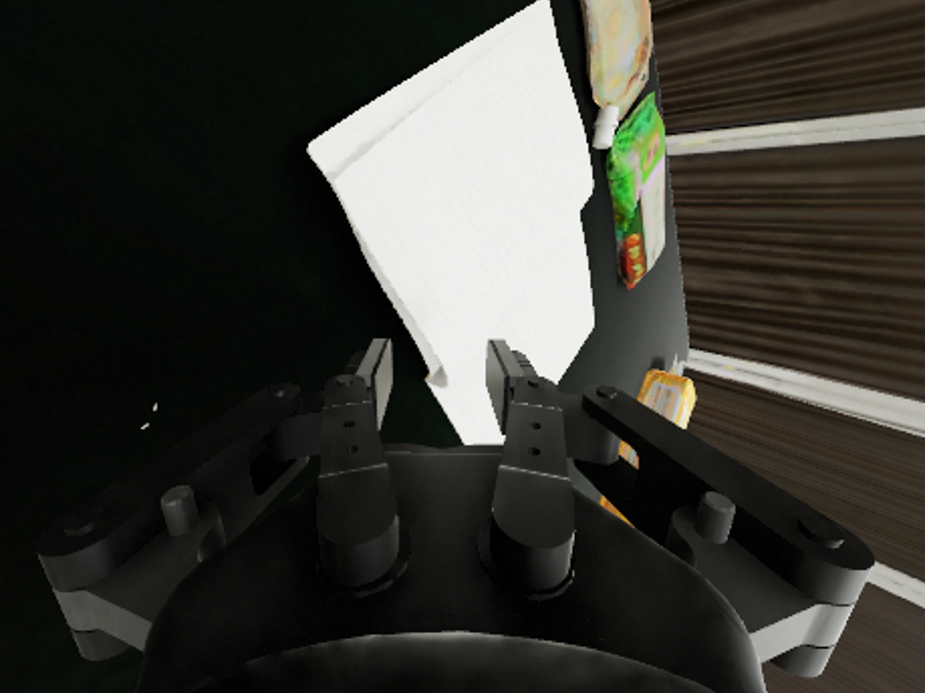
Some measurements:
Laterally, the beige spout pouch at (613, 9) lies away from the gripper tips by twelve centimetres right.
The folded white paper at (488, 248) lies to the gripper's right.
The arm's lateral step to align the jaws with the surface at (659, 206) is twenty-four centimetres right.
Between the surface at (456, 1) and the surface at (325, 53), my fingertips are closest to the surface at (325, 53).
